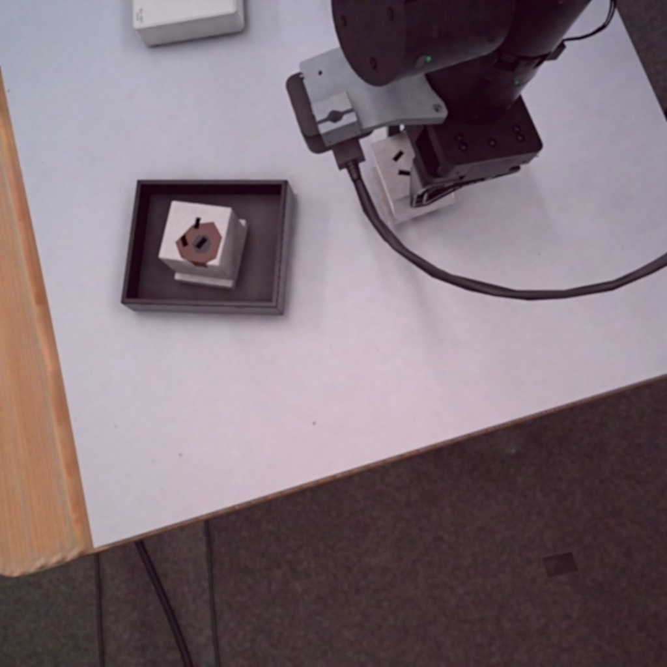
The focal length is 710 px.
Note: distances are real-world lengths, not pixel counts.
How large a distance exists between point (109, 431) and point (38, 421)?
0.075 m

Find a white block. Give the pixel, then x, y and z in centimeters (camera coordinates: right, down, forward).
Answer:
[218, 234], at (-8.1, -7.0, 50.0)

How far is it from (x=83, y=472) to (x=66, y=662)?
2.403 ft

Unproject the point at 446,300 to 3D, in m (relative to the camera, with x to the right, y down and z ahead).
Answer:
(0.083, -0.024, 0.516)

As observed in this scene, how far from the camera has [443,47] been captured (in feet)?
0.967

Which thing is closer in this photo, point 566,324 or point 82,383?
point 566,324

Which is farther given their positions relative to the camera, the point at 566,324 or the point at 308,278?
the point at 308,278

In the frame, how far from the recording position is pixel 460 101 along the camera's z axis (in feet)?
1.256

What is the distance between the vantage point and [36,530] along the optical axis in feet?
1.781

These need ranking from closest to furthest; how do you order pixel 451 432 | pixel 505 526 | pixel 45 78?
1. pixel 451 432
2. pixel 45 78
3. pixel 505 526

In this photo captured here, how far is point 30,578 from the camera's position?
1129mm

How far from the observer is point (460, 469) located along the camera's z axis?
1073mm

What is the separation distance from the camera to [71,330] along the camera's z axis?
0.553m

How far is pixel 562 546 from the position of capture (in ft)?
3.377

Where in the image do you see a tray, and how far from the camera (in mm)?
(262,274), 536 mm

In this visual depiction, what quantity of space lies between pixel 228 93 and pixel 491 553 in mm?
765

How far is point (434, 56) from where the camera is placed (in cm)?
29.7

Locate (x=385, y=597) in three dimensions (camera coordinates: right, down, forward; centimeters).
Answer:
(7.8, 39.2, 104.8)

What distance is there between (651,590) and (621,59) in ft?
2.529
